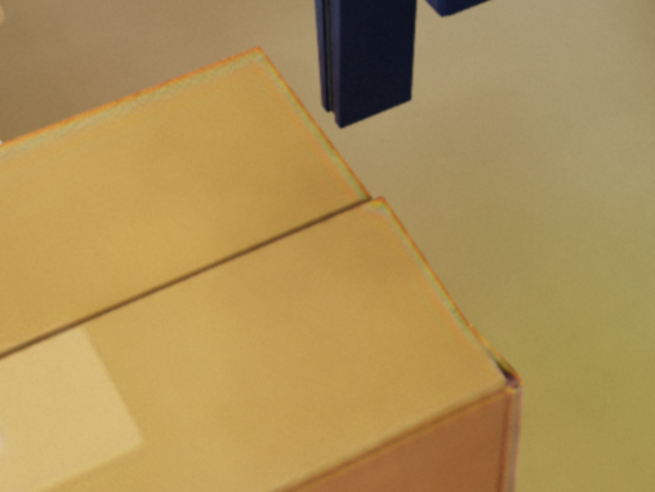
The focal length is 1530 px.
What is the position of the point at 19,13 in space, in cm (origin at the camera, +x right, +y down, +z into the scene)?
(-47.1, -35.5, 235.1)

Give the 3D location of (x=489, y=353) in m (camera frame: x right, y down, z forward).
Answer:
(0.050, 0.033, 0.472)

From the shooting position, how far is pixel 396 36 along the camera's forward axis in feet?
1.55

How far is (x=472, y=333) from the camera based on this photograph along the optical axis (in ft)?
1.55

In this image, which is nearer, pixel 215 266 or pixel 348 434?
pixel 348 434

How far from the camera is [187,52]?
228.1 cm

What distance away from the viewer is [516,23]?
229.8 centimetres

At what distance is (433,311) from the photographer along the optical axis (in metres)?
0.48

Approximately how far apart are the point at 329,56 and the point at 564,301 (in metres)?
1.51

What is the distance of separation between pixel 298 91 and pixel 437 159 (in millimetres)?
242

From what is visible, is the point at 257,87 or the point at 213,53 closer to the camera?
the point at 257,87

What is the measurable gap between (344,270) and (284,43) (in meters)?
1.83

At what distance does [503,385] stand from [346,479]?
2.19 inches

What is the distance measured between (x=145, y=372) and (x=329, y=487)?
0.07m

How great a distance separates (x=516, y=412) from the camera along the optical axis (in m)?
0.47

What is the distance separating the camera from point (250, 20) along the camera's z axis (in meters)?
2.32

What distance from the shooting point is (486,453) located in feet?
1.59

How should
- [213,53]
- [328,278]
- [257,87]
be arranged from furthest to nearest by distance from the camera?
[213,53] > [257,87] > [328,278]

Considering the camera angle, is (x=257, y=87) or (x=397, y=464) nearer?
(x=397, y=464)

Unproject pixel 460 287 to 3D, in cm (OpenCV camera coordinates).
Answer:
(17.2, 5.3, 197.2)

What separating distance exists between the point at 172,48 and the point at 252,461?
1.89 m

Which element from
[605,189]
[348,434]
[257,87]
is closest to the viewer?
[348,434]

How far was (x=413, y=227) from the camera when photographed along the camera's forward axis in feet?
6.70
